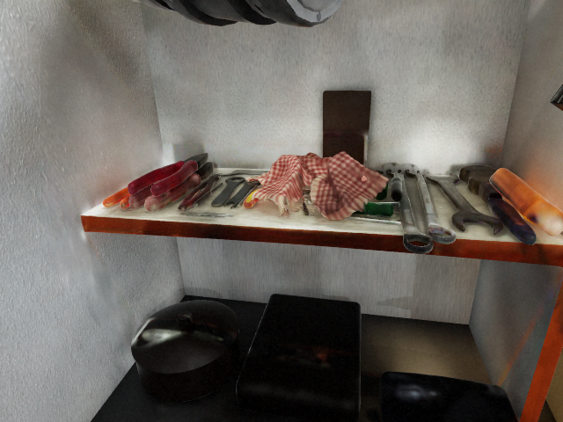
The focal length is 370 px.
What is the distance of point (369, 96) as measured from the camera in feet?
2.165

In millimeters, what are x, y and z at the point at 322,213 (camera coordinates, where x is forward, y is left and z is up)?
(527, -59, -3)

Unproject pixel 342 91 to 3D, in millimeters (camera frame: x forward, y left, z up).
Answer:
(667, -111, 216)

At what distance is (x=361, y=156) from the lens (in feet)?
2.311

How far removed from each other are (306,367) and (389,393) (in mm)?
139

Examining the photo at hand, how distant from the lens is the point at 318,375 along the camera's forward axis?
616mm

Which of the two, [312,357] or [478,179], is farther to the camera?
[312,357]

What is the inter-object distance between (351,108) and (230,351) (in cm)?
49.7

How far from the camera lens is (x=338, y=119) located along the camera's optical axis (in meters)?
0.686

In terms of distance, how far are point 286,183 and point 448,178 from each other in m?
0.306

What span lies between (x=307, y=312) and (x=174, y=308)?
273mm

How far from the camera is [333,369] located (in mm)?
627

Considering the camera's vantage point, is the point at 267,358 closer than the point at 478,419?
No

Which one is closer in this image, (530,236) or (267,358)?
(530,236)

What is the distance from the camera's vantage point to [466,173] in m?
0.651

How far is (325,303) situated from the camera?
795mm

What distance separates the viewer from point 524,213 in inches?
17.66
